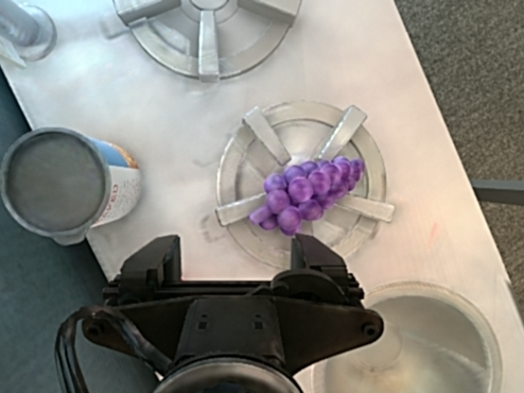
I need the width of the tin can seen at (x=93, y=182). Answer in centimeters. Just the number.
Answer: 6.1
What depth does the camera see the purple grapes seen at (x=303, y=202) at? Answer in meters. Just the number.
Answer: 0.261
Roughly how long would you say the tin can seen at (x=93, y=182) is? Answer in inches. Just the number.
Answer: 3.5
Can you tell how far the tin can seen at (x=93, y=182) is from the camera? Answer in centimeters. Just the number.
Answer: 22.1
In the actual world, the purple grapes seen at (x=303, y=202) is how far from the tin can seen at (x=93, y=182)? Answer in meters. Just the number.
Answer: 0.136
